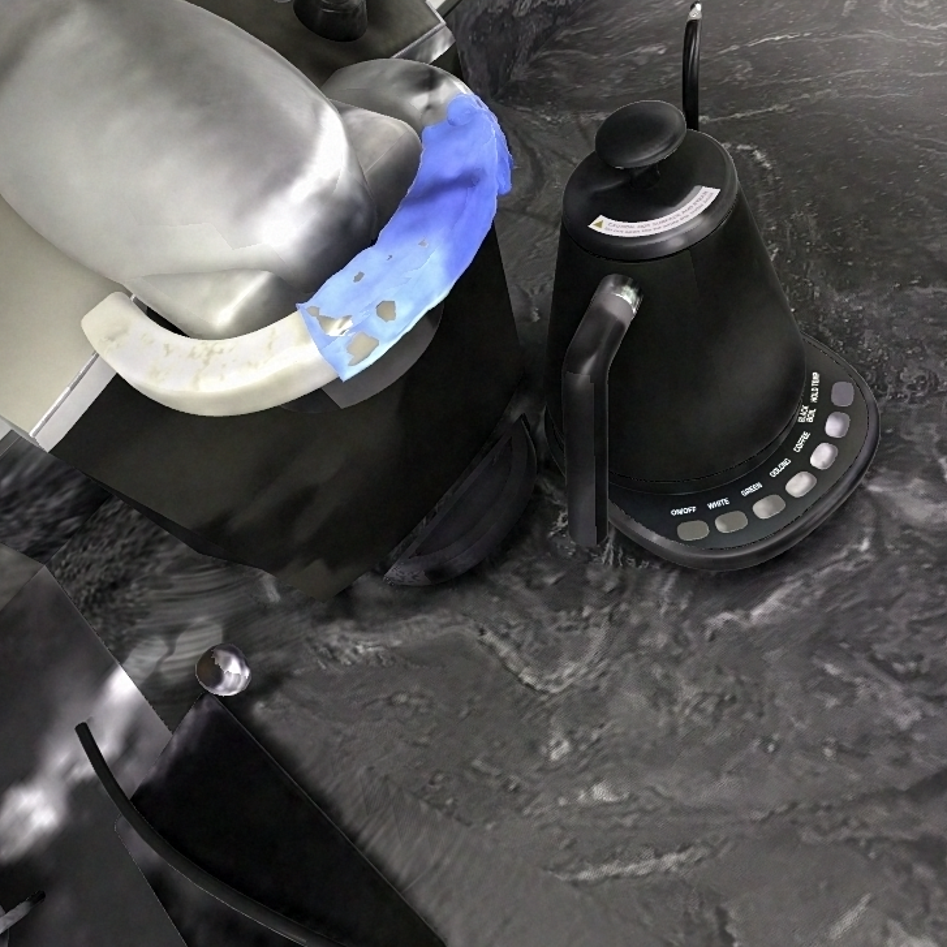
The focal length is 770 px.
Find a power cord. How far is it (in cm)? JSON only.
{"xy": [242, 900], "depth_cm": 41.8}
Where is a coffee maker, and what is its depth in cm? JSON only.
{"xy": [97, 177], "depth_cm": 24.8}
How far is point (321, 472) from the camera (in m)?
0.414
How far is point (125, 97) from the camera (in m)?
0.246
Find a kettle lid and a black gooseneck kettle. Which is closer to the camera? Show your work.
Kettle lid: pixel (658, 188), depth ≈ 33.0 cm
Black gooseneck kettle: pixel (631, 410), depth ≈ 39.0 cm
Depths: 33.0 < 39.0
Closer: kettle lid
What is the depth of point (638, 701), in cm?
41.6
